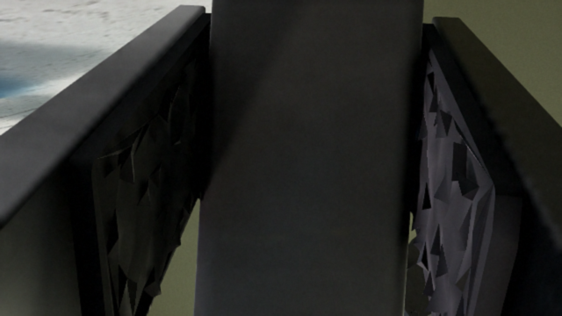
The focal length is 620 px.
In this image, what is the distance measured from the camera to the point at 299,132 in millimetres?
77

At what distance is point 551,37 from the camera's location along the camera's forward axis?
5.227 feet

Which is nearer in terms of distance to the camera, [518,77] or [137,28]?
[137,28]

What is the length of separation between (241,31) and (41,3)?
6.20 inches

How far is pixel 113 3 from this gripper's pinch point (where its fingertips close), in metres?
0.156

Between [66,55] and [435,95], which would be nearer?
[435,95]

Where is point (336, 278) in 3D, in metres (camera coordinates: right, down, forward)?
(0.007, 0.015, 0.076)

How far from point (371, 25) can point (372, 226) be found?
25mm

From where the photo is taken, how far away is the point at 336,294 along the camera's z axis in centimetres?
7.6

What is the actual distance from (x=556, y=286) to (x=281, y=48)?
49 millimetres

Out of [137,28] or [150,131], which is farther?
[137,28]

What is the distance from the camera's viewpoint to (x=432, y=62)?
0.243 feet

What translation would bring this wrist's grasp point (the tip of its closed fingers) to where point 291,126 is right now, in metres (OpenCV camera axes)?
(-0.004, 0.007, -0.018)

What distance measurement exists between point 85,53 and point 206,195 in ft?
0.771

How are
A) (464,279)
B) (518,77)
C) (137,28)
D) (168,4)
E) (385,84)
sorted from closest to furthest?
1. (464,279)
2. (385,84)
3. (168,4)
4. (137,28)
5. (518,77)

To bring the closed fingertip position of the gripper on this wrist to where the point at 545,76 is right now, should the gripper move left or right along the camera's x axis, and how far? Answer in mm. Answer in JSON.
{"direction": "right", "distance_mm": 678}

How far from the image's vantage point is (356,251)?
76mm

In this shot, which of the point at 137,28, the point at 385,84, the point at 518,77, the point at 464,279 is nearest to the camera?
the point at 464,279

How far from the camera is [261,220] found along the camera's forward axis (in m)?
0.077

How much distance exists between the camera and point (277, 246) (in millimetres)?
77

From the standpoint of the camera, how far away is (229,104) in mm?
78

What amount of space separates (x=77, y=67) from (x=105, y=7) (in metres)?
0.091

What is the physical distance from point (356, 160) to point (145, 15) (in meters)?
0.196

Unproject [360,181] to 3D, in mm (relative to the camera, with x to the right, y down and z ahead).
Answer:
(10, 3, 77)

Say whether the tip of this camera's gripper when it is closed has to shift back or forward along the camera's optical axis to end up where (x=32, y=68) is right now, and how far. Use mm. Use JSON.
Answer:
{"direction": "forward", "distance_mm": 198}

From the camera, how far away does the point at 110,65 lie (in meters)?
0.065

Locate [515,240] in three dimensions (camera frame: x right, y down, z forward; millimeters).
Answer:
(17, 6, 45)
